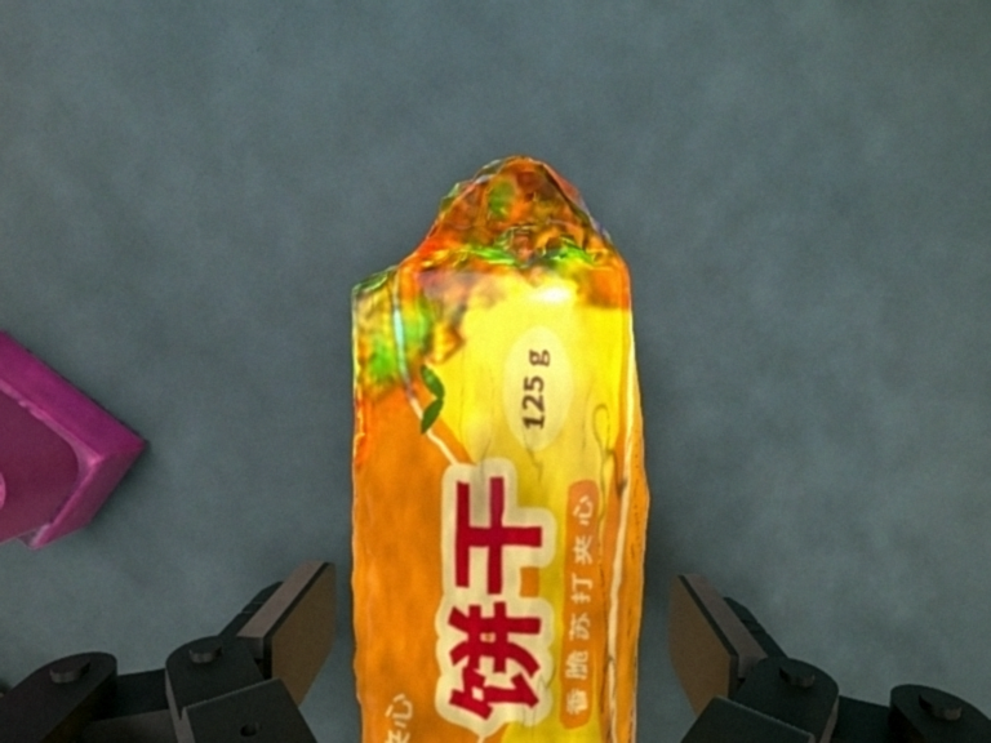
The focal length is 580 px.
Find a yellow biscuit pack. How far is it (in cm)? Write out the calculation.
Location: (449, 603)
Edges: (353, 449), (643, 449)
Size in pixels = 643 − 353 = 290 px
Actual size ≈ 5.3 cm
Depth = focal length × actual size ÷ size in pixels = 580 × 5.3 ÷ 290 = 10.6 cm
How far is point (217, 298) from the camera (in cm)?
16.0
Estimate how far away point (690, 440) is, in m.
0.160
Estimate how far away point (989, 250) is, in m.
0.153
